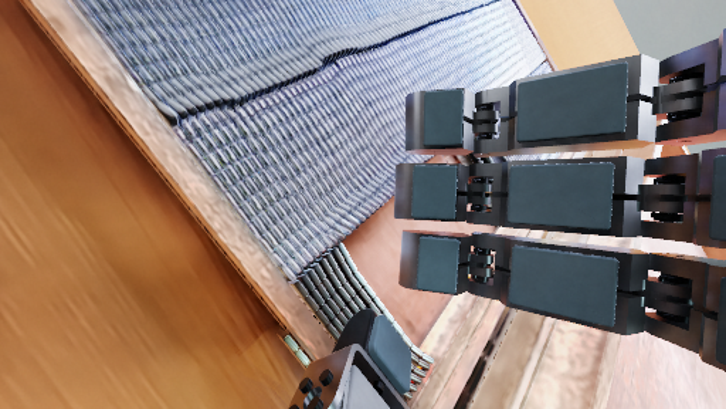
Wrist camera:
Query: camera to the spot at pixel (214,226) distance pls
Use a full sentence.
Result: The spot at pixel (214,226) lies at roughly 4.2 in from the camera.
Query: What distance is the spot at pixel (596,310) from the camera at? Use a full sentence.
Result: The z-distance from the camera to the spot at pixel (596,310) is 3.5 in.
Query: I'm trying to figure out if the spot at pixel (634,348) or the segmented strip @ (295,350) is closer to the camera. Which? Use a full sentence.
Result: For the spot at pixel (634,348) versus the segmented strip @ (295,350), closer to the camera is the segmented strip @ (295,350).
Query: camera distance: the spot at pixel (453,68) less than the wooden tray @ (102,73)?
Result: no
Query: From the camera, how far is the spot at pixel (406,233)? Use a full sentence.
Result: From the lens, the spot at pixel (406,233) is about 4.6 in away.
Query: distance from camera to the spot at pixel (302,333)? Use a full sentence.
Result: From the lens, the spot at pixel (302,333) is about 4.5 in away.
